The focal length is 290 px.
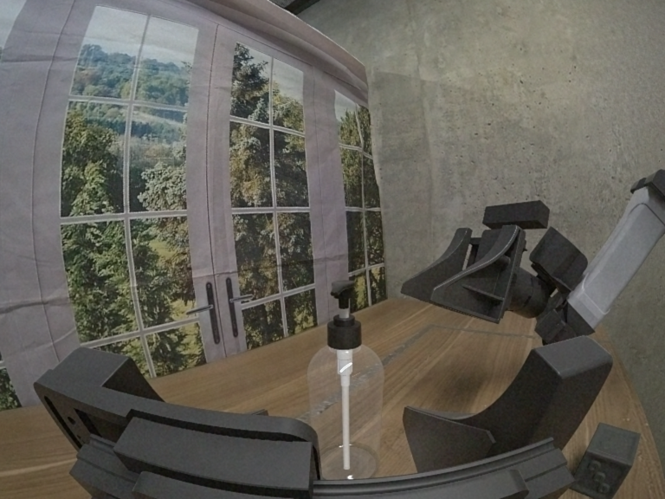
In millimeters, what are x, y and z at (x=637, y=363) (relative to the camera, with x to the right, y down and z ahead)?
(918, 342, 473)

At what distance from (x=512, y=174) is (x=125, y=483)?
948mm

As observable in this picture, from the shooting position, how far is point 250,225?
1.971 ft

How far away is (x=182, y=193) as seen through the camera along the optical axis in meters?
0.47

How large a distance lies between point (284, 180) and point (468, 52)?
2.532 feet

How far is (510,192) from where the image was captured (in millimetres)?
748

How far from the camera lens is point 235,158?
565mm

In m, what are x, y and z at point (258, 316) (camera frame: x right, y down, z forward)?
(-0.163, 0.148, 0.616)

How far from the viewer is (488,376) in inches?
16.29

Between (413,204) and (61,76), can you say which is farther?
(413,204)

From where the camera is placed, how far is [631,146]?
469 millimetres

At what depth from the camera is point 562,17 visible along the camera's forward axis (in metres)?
0.51

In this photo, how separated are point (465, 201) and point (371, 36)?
0.80m

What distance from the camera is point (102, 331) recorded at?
35.7 cm

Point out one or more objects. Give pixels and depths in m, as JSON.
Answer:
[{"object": "black pump nozzle", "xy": [349, 327], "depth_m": 0.232}, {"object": "dark gray block", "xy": [600, 437], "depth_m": 0.150}]

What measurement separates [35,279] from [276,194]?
527 mm

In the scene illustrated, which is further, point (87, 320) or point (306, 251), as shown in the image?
point (306, 251)

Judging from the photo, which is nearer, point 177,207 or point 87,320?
point 87,320
